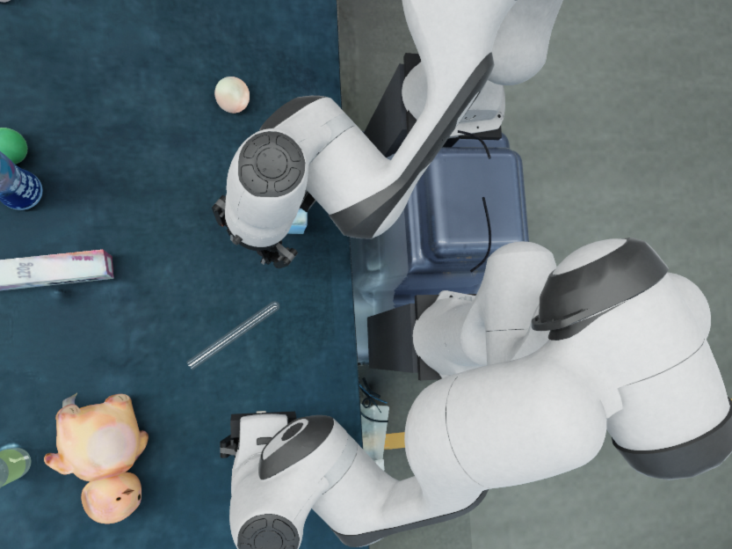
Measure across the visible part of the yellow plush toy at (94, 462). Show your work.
True span ≈ 17.9 cm
Edge pixels: (88, 515), (101, 403)
Apparent span = √((101 - 88)² + (515 - 403)²) = 113 px
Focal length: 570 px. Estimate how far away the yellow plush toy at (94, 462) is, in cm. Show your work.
Distance from the camera = focal length × true span / apparent span = 570 × 17.9 / 113 = 90.3 cm
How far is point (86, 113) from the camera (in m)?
1.058
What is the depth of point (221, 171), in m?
1.101
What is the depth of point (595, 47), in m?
2.156
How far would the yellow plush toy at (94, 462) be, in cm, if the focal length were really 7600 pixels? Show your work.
Distance from the camera = focal length × true span / apparent span = 7600 × 17.9 / 113 = 1203.9 cm
